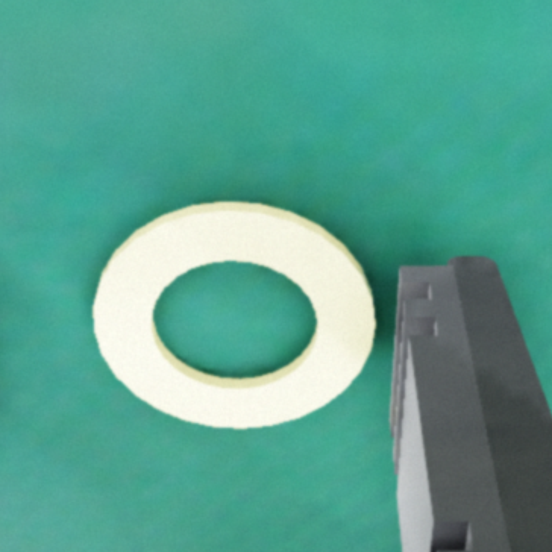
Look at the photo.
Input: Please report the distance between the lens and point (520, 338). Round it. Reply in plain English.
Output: The camera is separated from point (520, 338) by 7 centimetres.
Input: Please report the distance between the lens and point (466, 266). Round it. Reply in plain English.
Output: The camera is separated from point (466, 266) by 8 centimetres.
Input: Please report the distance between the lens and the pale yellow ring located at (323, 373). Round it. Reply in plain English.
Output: The camera is separated from the pale yellow ring located at (323, 373) by 9 centimetres.
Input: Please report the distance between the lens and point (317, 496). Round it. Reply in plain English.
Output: The camera is separated from point (317, 496) by 10 centimetres.
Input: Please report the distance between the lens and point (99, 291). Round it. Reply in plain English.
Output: The camera is separated from point (99, 291) by 9 centimetres.
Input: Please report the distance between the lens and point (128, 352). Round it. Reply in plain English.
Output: The camera is separated from point (128, 352) by 9 centimetres.
